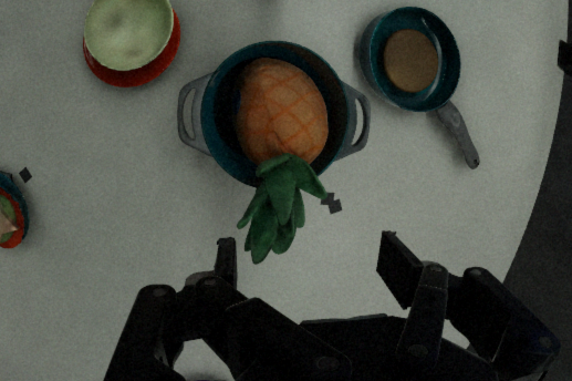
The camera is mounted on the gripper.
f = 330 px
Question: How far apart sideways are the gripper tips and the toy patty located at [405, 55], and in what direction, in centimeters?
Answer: About 13 cm to the right.

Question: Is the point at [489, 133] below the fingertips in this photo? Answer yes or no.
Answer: No.

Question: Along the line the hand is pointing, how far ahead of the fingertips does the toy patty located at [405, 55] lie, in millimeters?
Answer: Roughly 157 mm ahead of the tips.

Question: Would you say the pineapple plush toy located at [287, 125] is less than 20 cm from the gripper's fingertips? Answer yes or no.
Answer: yes

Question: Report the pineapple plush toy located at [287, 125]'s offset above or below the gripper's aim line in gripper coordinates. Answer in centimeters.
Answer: You'd move 6 cm up.

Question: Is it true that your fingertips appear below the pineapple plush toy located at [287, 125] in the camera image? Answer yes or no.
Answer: Yes.

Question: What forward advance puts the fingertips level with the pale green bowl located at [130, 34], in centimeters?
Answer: Approx. 15 cm.

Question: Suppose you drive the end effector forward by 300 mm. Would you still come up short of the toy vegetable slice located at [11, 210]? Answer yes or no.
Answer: no

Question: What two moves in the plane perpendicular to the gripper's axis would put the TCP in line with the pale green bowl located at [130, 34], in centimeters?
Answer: You'd move 14 cm to the left and 14 cm up.

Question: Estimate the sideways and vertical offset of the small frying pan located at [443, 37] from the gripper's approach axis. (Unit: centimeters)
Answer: Aligning the claw with the small frying pan located at [443, 37] in the gripper frame takes 18 cm to the right and 16 cm up.

